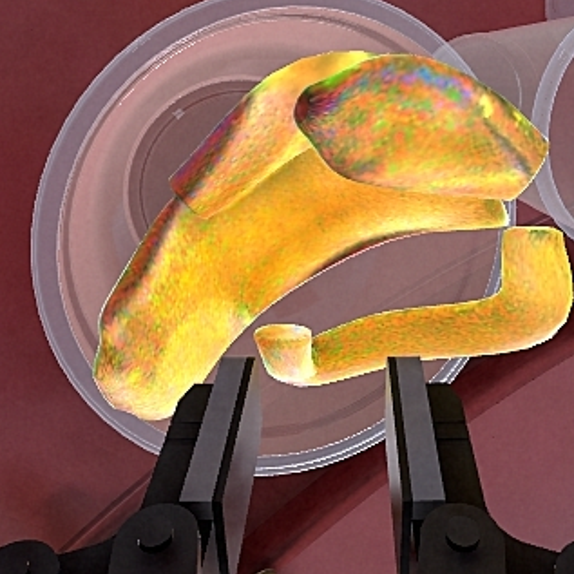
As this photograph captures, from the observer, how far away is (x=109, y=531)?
0.254 m

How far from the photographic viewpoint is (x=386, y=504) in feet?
0.790

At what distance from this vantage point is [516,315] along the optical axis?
0.470 feet

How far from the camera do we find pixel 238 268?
0.622 feet

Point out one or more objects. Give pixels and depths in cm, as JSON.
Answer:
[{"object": "yellow banana peel", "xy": [326, 174], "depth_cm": 17.8}]

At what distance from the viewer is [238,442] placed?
12.9 cm

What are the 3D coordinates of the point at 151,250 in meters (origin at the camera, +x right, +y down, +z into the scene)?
(-0.030, -0.010, 0.165)

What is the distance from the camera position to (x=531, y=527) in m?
0.265

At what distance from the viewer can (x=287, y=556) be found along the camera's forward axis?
0.770 ft

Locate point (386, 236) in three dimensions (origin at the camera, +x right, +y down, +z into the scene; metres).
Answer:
(0.027, -0.015, 0.186)

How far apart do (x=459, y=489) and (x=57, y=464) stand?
157 millimetres

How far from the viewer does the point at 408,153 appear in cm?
12.1
